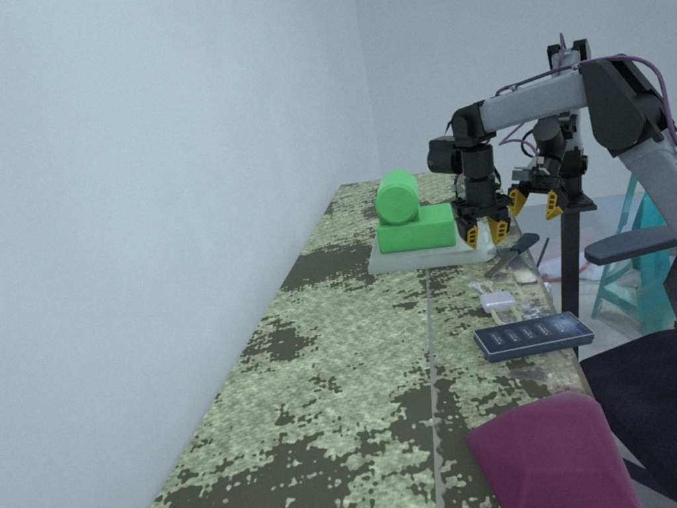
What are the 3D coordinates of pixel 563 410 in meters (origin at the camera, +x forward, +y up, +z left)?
(0.532, -0.186, -0.267)

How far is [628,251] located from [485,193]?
0.664m

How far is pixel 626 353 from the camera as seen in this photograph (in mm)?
1275

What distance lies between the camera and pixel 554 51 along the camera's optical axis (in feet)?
3.821

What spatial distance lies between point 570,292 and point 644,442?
0.547 meters

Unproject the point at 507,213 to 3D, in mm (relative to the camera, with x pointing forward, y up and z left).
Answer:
(852, 77, -321)

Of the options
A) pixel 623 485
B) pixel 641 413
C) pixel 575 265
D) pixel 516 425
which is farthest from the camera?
pixel 575 265

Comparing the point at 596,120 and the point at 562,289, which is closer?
the point at 596,120

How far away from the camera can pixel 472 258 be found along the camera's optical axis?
3.504 ft

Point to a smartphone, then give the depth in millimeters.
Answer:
[564, 337], 715 millimeters

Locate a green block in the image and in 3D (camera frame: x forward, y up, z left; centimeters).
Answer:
(396, 235), at (111.0, 4.5, -14.3)

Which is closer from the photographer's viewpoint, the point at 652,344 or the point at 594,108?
the point at 594,108

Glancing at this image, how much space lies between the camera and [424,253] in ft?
3.608

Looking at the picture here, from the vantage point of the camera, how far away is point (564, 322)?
29.59 inches

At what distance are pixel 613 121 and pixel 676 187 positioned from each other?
12.0cm

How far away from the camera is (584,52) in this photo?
114.7 cm

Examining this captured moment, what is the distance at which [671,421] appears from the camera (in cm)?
103.8

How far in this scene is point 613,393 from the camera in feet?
3.770

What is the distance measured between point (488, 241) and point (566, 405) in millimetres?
590

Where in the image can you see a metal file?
[521, 247]
